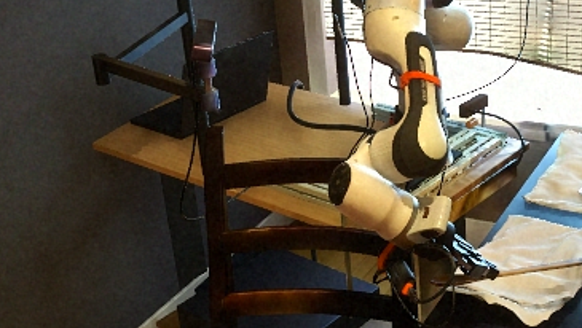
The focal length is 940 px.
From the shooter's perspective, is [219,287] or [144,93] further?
[144,93]

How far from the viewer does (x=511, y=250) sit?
6.137ft

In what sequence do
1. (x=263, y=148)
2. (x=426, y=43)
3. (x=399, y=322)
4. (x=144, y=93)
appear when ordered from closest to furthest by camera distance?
(x=426, y=43), (x=399, y=322), (x=263, y=148), (x=144, y=93)

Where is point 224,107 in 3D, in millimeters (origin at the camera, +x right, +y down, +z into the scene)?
(-191, -162, 2697)

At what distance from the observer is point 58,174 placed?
8.448ft

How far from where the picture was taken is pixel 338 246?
1.87 meters

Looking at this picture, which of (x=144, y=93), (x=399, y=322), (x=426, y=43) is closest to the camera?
(x=426, y=43)

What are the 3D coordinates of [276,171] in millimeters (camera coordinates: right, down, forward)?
(-28, 14, 1865)

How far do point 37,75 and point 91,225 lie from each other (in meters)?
0.49

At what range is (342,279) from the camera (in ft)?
9.61

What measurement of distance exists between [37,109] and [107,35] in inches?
12.59

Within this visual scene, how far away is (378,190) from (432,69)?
22.9 centimetres

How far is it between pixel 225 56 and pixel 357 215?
116.1 cm

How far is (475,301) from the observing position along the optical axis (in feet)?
5.77

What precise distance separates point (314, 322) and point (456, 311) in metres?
1.04

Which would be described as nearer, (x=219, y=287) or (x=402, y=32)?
(x=402, y=32)

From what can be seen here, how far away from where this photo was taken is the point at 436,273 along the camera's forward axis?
2.27 m

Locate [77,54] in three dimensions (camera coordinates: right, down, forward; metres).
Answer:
(-0.579, -0.297, 2.569)

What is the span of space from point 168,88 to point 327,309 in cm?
55.7

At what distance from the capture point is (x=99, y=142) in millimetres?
2670

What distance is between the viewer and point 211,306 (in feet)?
6.37

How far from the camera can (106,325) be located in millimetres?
2840
